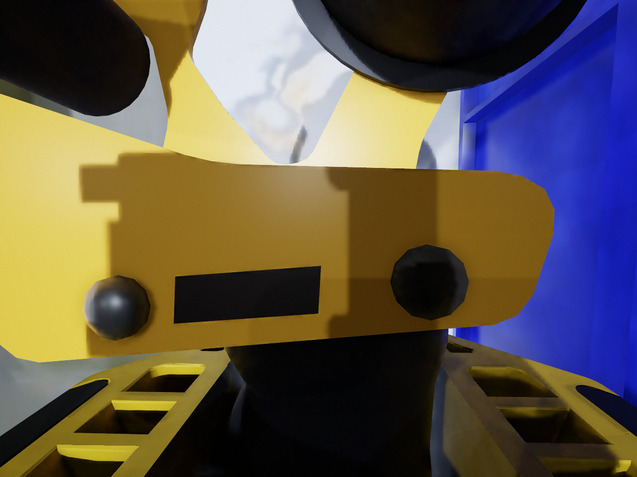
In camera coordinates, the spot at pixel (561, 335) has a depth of 181 millimetres.
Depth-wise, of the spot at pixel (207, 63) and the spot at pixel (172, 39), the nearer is the spot at pixel (172, 39).
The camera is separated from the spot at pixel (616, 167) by 131 millimetres.
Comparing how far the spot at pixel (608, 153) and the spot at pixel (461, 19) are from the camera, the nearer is the spot at pixel (461, 19).
